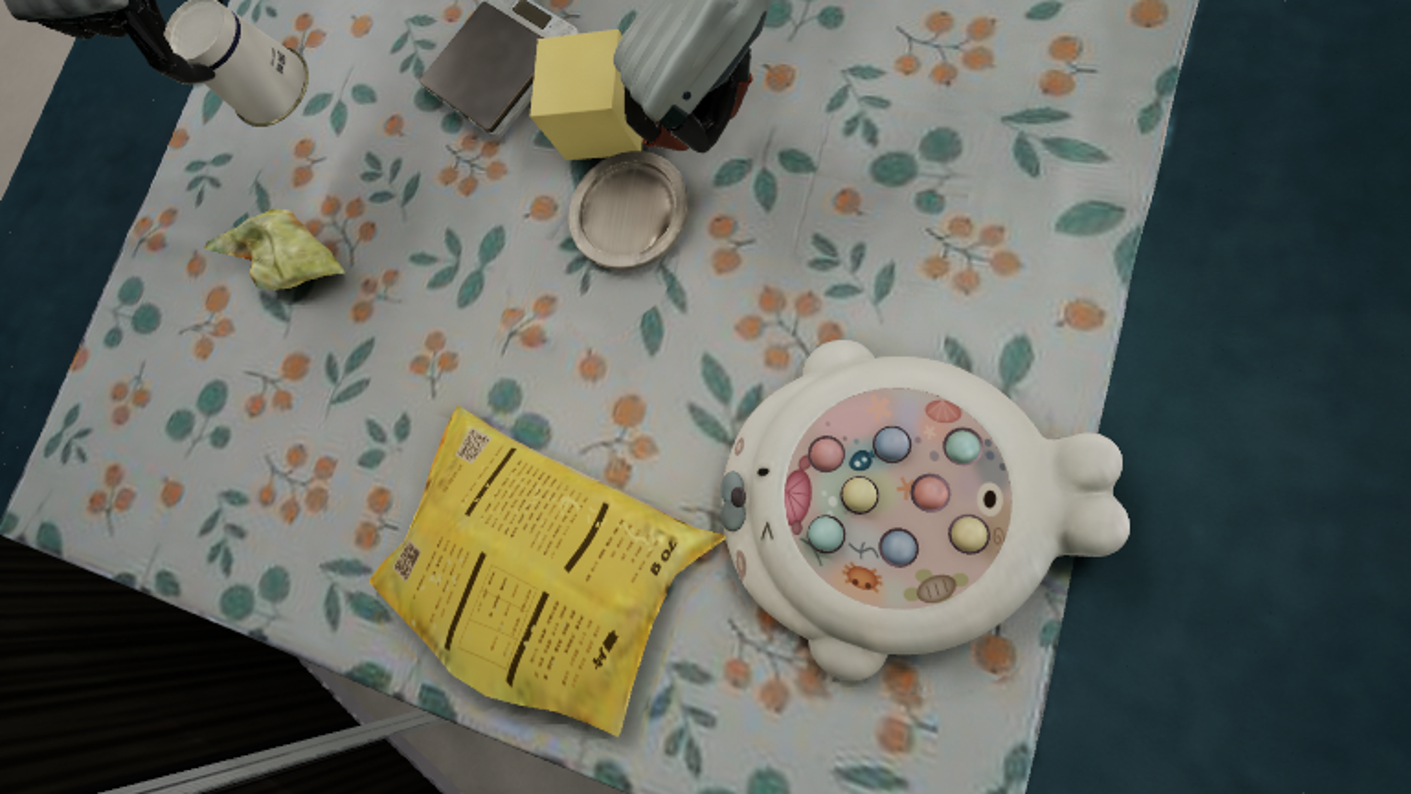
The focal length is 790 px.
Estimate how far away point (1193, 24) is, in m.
0.577
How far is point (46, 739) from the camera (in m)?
0.830
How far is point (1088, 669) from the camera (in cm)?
50.3
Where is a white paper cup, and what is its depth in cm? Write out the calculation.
Pixel: (197, 26)
Edges: (209, 87), (262, 31)
Size in pixels = √((262 - 209)² + (87 - 31)²) = 77 px
Real size ≈ 6.0 cm
Distance = focal length × real size / size in pixels = 790 × 6.0 / 77 = 61.6 cm
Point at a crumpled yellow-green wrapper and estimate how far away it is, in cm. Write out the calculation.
Pixel: (259, 238)
Edges: (252, 280), (305, 227)
Size in pixels = √((305 - 252)² + (280 - 227)²) = 75 px
Real size ≈ 6.7 cm
Distance = focal length × real size / size in pixels = 790 × 6.7 / 75 = 70.6 cm
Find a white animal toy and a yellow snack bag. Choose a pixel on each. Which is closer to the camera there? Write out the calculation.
White animal toy: at (873, 544), depth ≈ 50.4 cm
Yellow snack bag: at (572, 611), depth ≈ 55.6 cm
Comparison: 50.4 < 55.6
Closer: white animal toy
